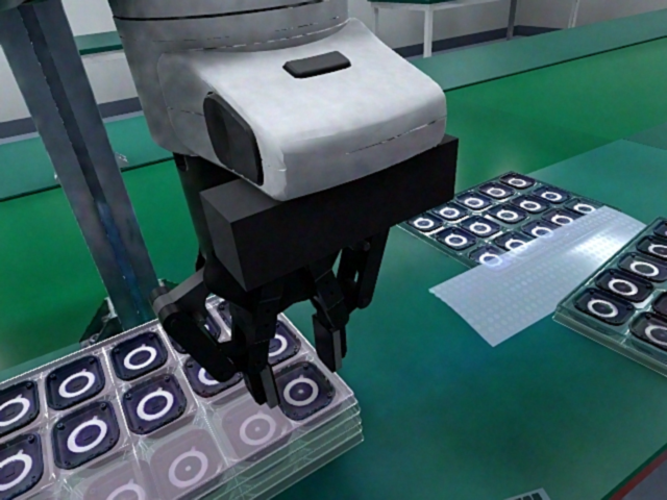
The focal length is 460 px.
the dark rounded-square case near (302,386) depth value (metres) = 0.310
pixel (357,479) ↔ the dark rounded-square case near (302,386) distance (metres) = 0.069
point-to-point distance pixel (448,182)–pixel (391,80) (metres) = 0.049
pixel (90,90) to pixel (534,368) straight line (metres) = 0.388
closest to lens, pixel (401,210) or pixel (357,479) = pixel (401,210)
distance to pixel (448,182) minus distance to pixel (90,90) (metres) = -0.137
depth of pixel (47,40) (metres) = 0.286
